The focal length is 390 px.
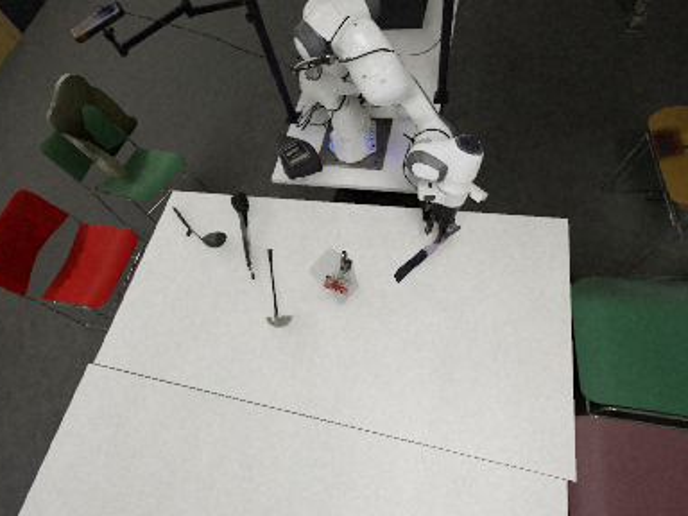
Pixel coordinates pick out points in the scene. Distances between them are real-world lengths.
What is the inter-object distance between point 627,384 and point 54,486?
6.039ft

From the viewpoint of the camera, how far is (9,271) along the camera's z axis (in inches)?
68.93

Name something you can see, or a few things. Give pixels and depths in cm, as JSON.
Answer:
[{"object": "red chair", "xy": [15, 253], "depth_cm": 178.4}, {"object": "green chair", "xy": [140, 183], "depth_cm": 207.3}]

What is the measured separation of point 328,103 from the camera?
128.5cm

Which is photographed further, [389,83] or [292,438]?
[292,438]

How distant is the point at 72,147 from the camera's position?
1.99 m

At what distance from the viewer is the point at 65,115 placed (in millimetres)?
1883

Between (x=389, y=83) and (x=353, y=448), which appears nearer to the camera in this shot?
(x=389, y=83)

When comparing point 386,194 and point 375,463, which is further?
point 386,194

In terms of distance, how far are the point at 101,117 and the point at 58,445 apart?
1614 mm

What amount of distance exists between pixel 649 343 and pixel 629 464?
0.40 meters

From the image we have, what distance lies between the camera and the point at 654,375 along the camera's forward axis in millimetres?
1337

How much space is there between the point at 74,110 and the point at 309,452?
199.0cm

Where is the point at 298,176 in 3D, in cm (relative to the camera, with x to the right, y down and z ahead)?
(-18.0, -31.3, 150.0)

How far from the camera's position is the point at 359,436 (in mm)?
1115

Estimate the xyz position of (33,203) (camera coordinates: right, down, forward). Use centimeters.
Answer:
(-152.6, -26.9, 182.7)

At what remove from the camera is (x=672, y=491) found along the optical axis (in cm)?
120.0

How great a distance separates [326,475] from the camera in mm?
1082
